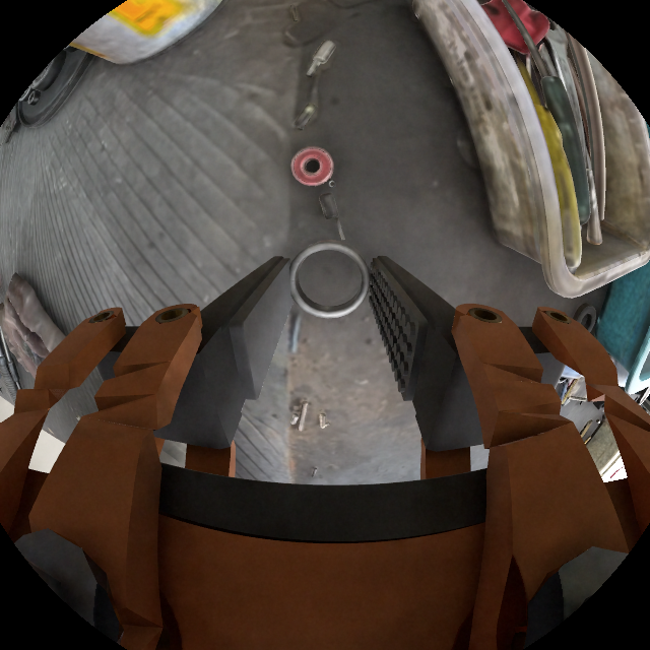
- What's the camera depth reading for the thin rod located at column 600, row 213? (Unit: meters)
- Approx. 0.07 m
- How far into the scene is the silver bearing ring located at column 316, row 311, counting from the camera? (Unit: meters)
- Approx. 0.11 m
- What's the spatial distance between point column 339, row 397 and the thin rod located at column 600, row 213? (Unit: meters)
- Approx. 0.19 m
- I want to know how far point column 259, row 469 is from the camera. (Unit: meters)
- Approx. 0.21 m
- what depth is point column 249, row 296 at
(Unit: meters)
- Approx. 0.06 m
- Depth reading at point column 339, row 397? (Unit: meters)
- Approx. 0.16 m
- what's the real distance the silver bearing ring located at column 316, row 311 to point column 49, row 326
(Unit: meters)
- Approx. 0.23 m
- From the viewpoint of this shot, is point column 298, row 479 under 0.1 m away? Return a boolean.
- False
